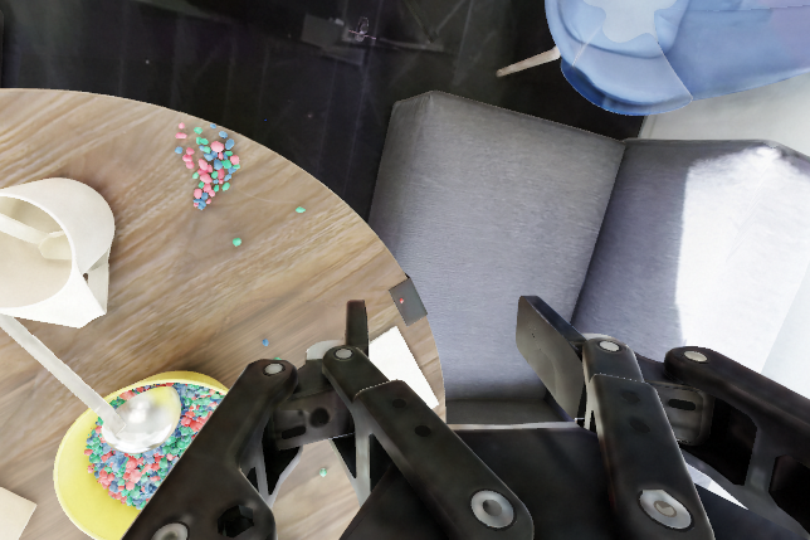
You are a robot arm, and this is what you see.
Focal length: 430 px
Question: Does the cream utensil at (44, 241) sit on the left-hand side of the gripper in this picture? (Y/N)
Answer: Y

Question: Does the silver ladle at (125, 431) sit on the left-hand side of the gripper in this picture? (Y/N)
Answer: Y

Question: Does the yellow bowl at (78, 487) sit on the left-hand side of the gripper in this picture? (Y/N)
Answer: Y

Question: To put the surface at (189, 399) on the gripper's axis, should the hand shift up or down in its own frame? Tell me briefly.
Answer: The gripper should go down.

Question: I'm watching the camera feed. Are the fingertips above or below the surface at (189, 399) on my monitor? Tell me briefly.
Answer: In the photo, the fingertips are above the surface at (189, 399).

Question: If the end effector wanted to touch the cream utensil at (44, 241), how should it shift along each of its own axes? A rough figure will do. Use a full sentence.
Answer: It's 28 centimetres left, 2 centimetres down and 18 centimetres forward in the gripper's frame.

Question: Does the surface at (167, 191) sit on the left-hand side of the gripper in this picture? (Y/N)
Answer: Y

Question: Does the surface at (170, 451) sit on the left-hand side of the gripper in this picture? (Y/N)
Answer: Y

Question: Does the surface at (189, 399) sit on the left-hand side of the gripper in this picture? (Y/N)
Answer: Y

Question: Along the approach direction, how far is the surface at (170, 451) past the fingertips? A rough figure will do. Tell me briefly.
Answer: It's 19 centimetres.

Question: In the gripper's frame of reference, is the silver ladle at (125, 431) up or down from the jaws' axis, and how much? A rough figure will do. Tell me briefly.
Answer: About 17 centimetres down.

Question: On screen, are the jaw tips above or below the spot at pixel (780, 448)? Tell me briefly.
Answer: The jaw tips appear above the spot at pixel (780, 448) in the shot.

